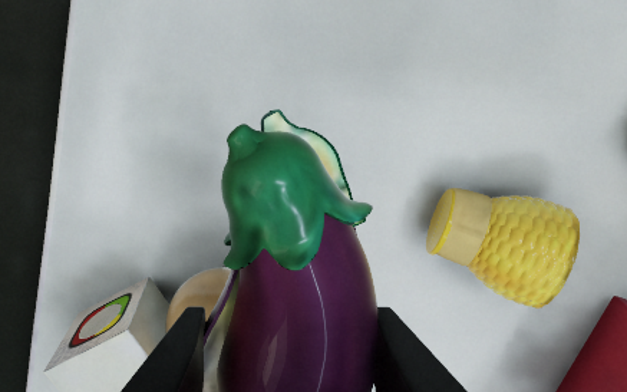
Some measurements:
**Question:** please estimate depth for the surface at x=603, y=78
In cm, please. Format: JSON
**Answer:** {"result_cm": 19.6}

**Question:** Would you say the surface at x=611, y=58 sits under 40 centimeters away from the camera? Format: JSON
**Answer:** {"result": true}

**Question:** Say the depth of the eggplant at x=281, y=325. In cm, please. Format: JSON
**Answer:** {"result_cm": 10.8}

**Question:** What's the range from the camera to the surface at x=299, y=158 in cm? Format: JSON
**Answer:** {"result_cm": 10.2}

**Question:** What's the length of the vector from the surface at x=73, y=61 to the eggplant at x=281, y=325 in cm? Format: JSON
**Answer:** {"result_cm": 12.9}

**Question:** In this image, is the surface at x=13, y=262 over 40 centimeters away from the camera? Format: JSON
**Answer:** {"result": false}

